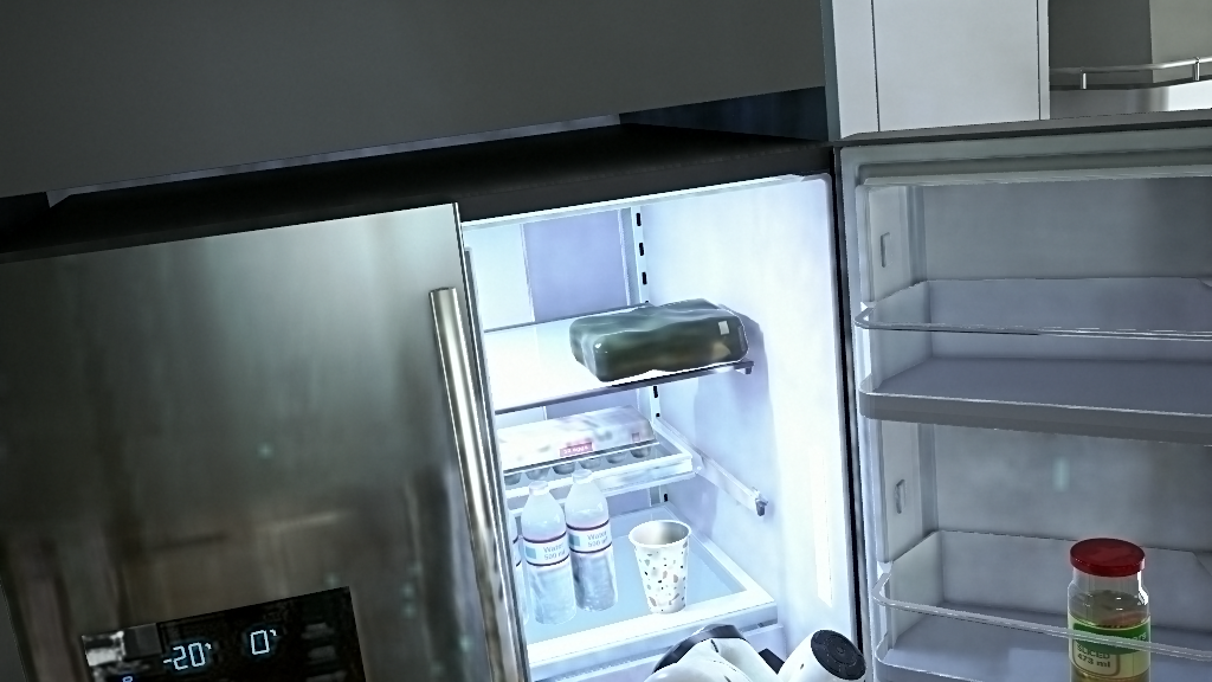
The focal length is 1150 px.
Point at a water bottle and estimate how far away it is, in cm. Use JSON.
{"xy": [586, 555], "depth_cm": 163.1}
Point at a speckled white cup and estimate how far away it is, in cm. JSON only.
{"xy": [666, 535], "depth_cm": 166.2}
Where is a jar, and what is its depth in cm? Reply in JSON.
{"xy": [1117, 604], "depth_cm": 105.9}
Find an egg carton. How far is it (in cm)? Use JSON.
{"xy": [561, 450], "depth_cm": 170.4}
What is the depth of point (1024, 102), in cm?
188.0
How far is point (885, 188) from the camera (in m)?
1.195
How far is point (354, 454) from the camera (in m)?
1.065
